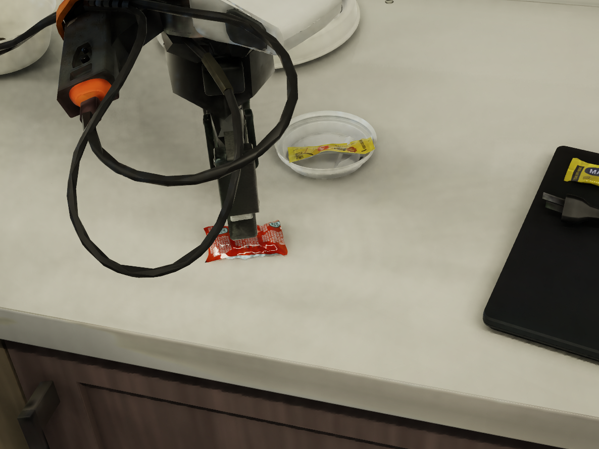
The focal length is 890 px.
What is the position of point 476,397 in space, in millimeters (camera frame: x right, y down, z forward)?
(120, 117, 605)

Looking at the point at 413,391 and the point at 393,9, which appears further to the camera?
the point at 393,9

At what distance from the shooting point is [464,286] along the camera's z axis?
685mm

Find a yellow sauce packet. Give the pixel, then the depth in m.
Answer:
(578, 168), 0.755 m

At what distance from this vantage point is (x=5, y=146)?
85.9 centimetres

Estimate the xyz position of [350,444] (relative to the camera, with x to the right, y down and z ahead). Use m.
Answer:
(0.042, 0.179, 0.728)

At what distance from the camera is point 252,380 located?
26.03 inches

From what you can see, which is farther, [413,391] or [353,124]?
[353,124]

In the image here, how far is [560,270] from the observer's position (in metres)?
0.666

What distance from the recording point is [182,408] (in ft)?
2.496

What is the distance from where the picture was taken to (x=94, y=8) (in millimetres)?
583

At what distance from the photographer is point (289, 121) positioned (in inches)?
18.13

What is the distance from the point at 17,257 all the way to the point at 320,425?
28.3 cm

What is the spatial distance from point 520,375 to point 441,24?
508 millimetres

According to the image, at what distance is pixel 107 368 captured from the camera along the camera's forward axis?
2.423 ft

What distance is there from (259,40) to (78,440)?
46.5cm

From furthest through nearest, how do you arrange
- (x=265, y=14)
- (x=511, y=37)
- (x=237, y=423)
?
1. (x=511, y=37)
2. (x=237, y=423)
3. (x=265, y=14)

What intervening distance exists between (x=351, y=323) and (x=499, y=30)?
47.3cm

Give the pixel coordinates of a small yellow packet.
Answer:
[359,148]
